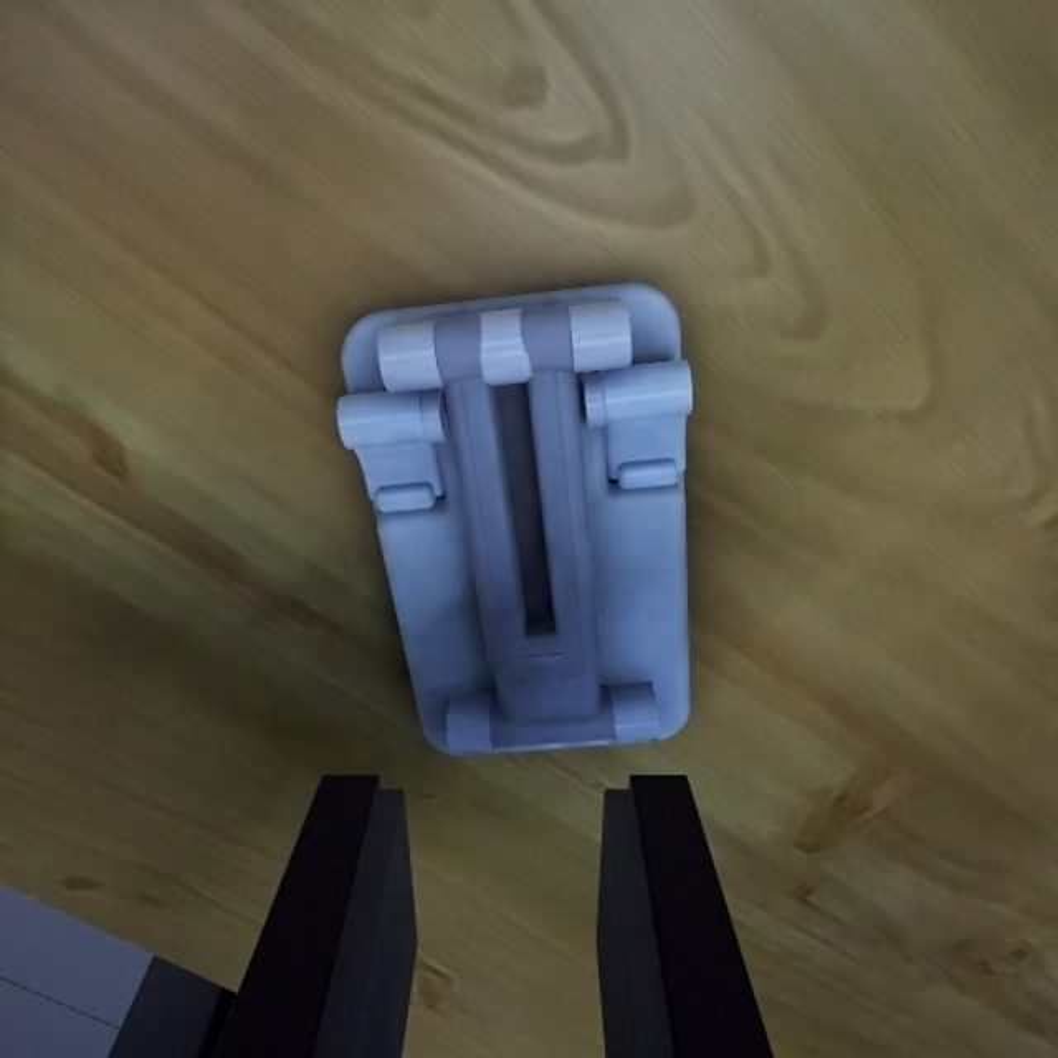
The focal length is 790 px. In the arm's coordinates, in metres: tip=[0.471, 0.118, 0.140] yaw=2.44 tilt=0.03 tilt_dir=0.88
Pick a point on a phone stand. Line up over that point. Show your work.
Phone stand: at (503, 458)
Going straight down, the gripper lands at: (514, 575)
Gap right in the picture ≈ -0.002 m
Gap up in the picture ≈ 0.023 m
Picture right, in the arm's axes = (cos(yaw), sin(yaw)) = (cos(2.44), sin(2.44)) = (-0.764, 0.645)
Picture up, in the arm's axes = (-sin(yaw), cos(yaw)) = (-0.645, -0.764)
Move = gap right · picture right + gap up · picture up = -0.002 · (-0.764, 0.645) + 0.023 · (-0.645, -0.764) = (-0.013, -0.019) m
Target = tip + move = (0.471, 0.118) + (-0.013, -0.019) = (0.458, 0.099) m
Distance to move = √((-0.013)² + (-0.019)²) = 0.023 m
Lined up to begin with (within 0.02 m)? 0.023 ≥ 0.02, so no
